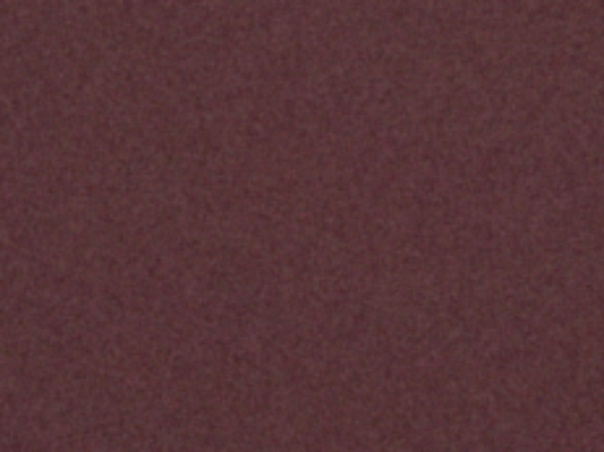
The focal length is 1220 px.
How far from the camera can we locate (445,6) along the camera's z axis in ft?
0.07

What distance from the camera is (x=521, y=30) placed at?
21 mm

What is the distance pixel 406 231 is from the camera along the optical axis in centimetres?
2.1

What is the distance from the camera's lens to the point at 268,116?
2.0cm

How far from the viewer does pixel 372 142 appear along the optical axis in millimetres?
20

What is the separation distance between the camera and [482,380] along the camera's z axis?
21 millimetres

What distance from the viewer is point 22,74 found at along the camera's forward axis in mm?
20

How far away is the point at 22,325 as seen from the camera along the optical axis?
0.066 feet
